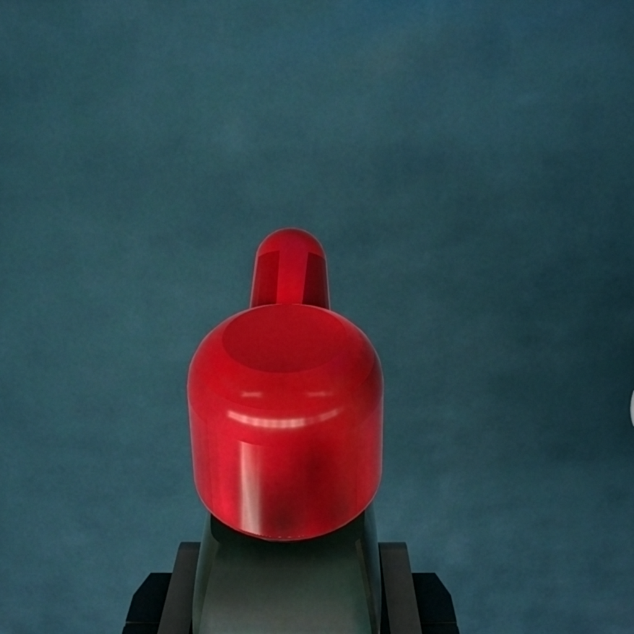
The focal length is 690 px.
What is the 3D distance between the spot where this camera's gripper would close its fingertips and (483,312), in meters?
0.112

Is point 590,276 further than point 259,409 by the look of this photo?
Yes

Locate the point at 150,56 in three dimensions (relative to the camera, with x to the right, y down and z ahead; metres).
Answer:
(-0.042, -0.066, 0.175)

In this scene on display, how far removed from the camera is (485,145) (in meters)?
0.185

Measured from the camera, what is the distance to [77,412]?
23.0cm

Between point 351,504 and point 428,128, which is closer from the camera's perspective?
point 351,504

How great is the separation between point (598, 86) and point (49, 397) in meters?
0.189

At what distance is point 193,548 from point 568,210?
136 millimetres

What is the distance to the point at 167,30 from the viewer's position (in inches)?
6.77

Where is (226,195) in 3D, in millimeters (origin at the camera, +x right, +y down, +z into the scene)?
(-25, -34, 193)

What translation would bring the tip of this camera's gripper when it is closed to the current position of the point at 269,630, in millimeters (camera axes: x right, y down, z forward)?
(-2, -9, -32)

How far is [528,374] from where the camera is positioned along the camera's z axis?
0.221 meters

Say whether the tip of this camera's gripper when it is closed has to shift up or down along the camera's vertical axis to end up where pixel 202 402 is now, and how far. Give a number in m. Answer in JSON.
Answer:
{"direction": "up", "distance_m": 0.042}

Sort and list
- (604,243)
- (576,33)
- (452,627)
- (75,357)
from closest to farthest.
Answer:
(452,627) → (576,33) → (604,243) → (75,357)

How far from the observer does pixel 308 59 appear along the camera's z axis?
175mm

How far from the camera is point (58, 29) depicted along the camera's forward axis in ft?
0.565

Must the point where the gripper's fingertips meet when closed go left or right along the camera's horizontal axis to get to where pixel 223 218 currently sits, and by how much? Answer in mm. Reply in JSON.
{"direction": "left", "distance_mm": 22}

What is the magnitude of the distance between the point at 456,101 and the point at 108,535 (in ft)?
0.641

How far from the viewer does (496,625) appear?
279 mm

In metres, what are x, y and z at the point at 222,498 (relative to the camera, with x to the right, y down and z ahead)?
(-0.013, 0.025, 0.094)

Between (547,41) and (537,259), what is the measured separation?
60mm

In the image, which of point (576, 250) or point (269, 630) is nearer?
point (269, 630)

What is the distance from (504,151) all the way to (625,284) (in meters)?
0.057

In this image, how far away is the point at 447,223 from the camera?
19.6 cm

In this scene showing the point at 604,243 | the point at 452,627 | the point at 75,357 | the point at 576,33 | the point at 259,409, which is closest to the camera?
the point at 259,409

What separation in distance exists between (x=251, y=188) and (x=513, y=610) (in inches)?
7.83

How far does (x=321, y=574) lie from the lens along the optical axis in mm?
98
